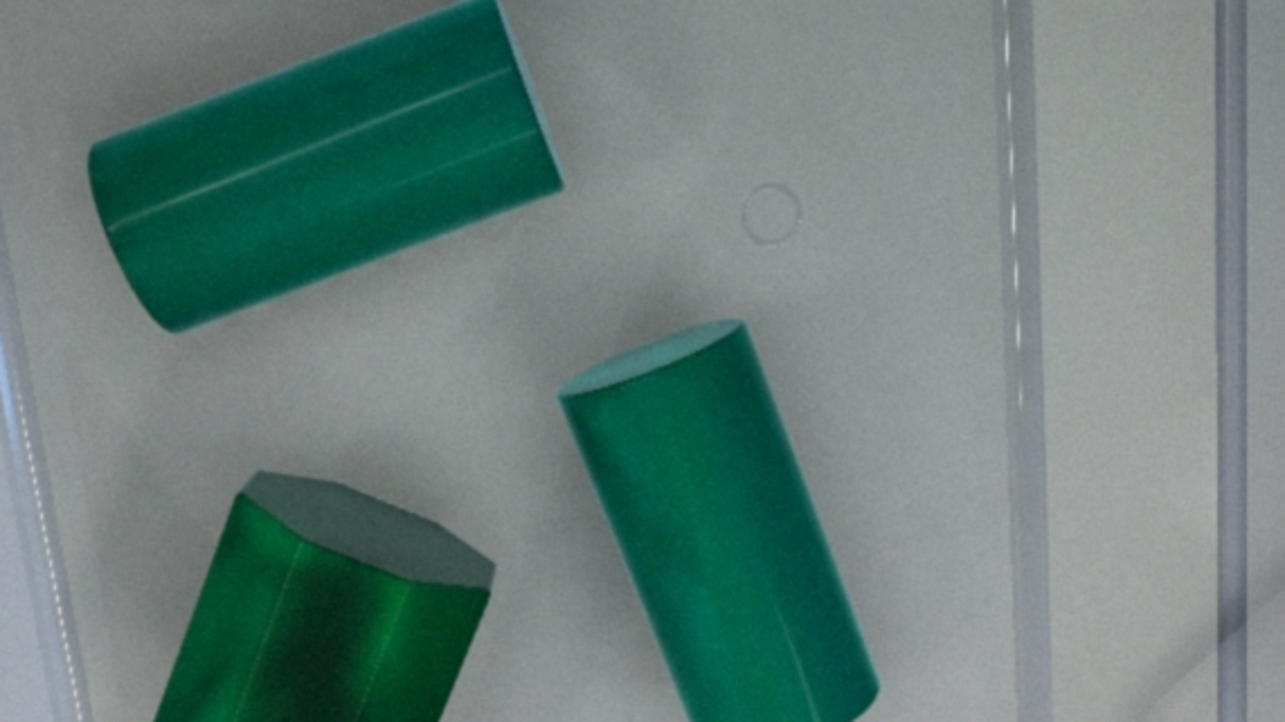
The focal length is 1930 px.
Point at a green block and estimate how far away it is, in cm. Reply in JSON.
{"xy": [453, 73], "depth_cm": 25.9}
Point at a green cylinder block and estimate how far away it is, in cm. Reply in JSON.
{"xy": [757, 610], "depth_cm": 27.7}
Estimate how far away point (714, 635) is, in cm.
27.9
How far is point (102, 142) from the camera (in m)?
0.268
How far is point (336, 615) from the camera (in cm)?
26.6
